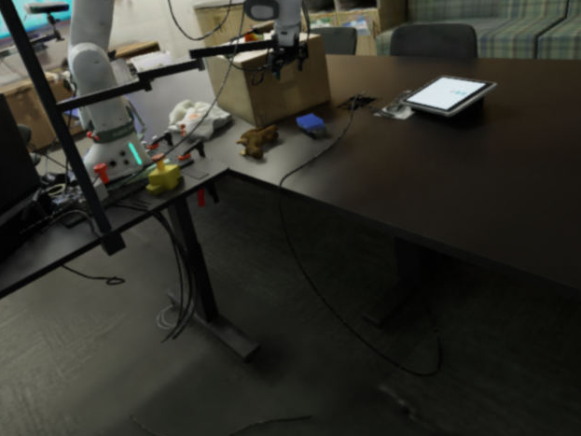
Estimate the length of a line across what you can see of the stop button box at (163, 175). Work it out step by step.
Real size ≈ 11.8 cm
Endpoints: (146, 187), (178, 165)
Size in pixels = √((178 - 146)² + (187 - 165)²) = 39 px
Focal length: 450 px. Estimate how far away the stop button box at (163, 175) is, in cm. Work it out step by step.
Distance from the camera = focal length · real size / size in pixels = 450 · 11.8 / 39 = 136.2 cm
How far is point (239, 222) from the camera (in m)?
2.602
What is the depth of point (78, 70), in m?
1.214
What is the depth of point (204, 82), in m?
2.652
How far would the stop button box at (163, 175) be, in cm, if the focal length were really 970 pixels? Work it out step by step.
Distance from the camera = focal length · real size / size in pixels = 970 · 11.8 / 39 = 293.5 cm
